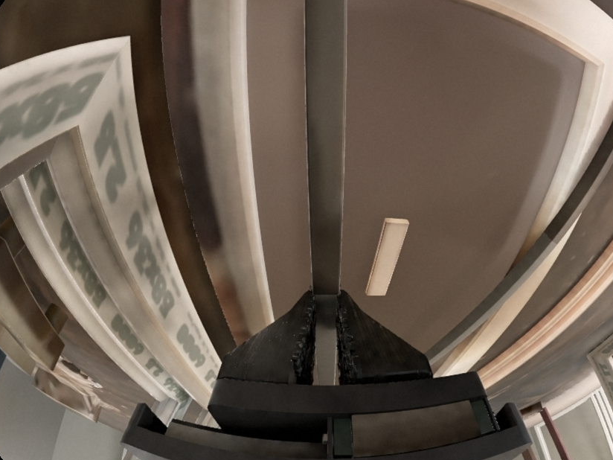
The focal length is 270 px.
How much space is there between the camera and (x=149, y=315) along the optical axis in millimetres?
218

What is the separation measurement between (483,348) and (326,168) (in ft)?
1.177

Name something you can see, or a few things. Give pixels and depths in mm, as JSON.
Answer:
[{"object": "long light-tan bar", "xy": [590, 285], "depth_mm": 228}, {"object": "pale offcut", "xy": [392, 228], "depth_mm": 191}, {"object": "dark grey strip", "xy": [591, 176], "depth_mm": 127}]

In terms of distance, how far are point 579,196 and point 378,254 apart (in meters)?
0.181

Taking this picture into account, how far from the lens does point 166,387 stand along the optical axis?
35.1 cm

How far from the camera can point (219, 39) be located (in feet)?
0.366

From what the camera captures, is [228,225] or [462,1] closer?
[462,1]

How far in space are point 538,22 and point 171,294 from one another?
335 millimetres

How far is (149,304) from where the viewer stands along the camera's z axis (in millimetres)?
189

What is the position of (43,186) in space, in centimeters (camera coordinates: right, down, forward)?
(-21.6, -3.5, 14.8)

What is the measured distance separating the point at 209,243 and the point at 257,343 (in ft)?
0.431

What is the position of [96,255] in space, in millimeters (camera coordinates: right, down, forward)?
(-155, 18, 159)

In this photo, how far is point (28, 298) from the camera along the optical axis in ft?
0.723

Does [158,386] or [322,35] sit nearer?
[322,35]

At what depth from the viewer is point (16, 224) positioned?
0.143 metres

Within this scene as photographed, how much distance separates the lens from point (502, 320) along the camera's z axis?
0.251 metres

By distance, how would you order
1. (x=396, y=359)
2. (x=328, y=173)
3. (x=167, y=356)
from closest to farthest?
(x=396, y=359) < (x=328, y=173) < (x=167, y=356)

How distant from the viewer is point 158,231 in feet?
0.615
